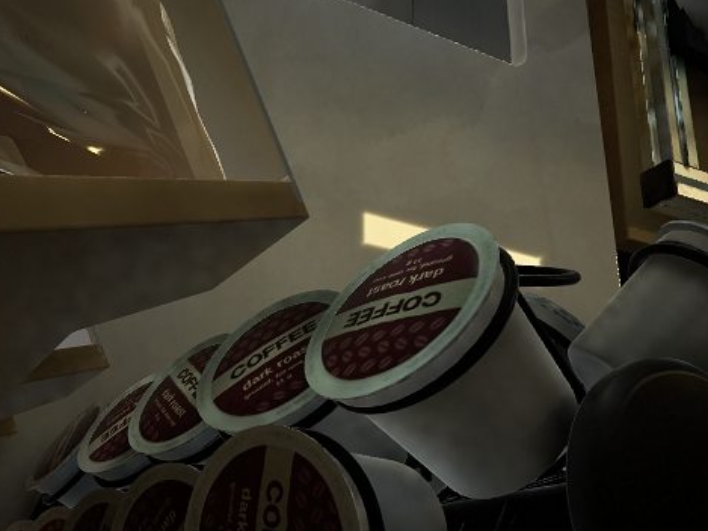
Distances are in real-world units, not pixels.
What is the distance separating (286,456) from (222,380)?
5.6cm

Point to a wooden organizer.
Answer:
(24,276)

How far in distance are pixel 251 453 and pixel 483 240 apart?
0.068 metres

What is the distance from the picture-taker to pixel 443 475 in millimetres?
196

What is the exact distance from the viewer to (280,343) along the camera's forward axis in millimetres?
237

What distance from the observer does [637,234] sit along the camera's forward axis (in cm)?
87.4

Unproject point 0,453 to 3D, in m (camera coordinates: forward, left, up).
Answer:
(0.435, 0.176, -0.094)

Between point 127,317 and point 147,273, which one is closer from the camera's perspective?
point 147,273

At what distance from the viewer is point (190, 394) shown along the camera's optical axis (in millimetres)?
277

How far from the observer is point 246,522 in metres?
0.189

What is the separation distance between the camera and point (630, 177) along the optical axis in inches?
35.30

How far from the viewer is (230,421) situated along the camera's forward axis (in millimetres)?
223

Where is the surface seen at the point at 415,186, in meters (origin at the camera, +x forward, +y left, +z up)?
(0.643, -0.045, 0.057)

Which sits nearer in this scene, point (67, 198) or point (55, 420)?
point (67, 198)

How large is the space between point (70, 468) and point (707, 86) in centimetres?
88.5

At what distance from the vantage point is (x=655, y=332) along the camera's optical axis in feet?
0.749

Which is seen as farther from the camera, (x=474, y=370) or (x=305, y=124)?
(x=305, y=124)

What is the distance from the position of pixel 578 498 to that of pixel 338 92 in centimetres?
49.0
